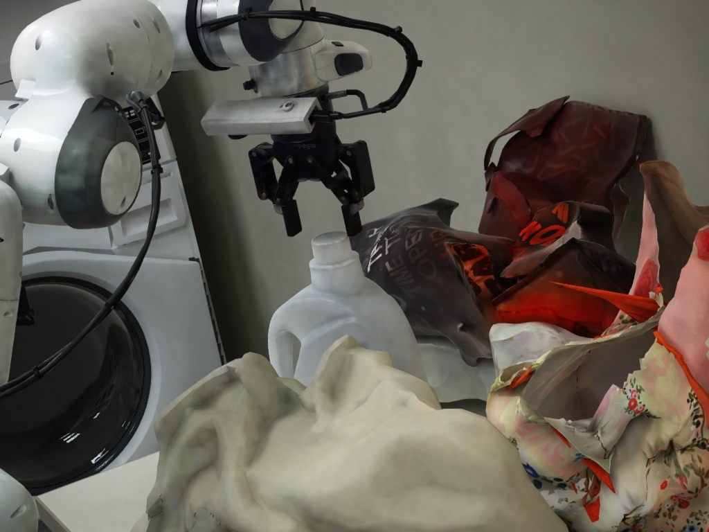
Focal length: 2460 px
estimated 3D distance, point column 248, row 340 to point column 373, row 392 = 2.37 m
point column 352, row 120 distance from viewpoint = 3.79 m
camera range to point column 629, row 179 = 3.00 m
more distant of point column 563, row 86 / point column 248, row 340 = Point column 248, row 340
